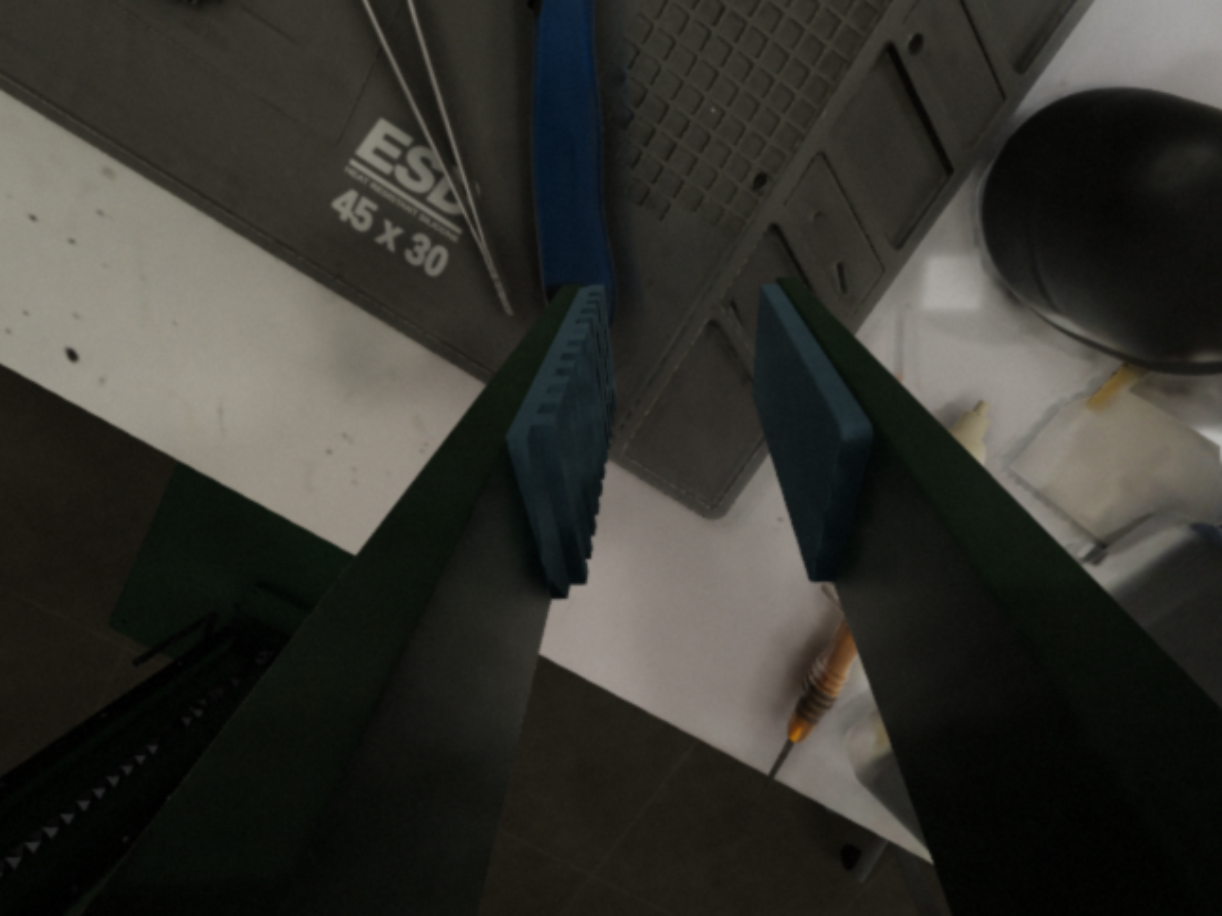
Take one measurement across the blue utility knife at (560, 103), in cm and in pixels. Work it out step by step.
Physical span ≈ 2.0 cm
Endpoints: (531, 106), (600, 101)
Apparent span = √((600 − 531)² + (106 − 101)²) = 69 px
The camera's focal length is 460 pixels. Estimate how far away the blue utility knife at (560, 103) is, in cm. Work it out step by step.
Depth = focal length × physical span / apparent span = 460 × 2.0 / 69 = 13.3 cm
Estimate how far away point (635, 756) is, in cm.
107.9
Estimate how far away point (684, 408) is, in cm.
16.5
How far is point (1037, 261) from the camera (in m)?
0.139
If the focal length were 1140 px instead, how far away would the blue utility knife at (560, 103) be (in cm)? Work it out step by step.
Depth = focal length × physical span / apparent span = 1140 × 2.0 / 69 = 33.0 cm
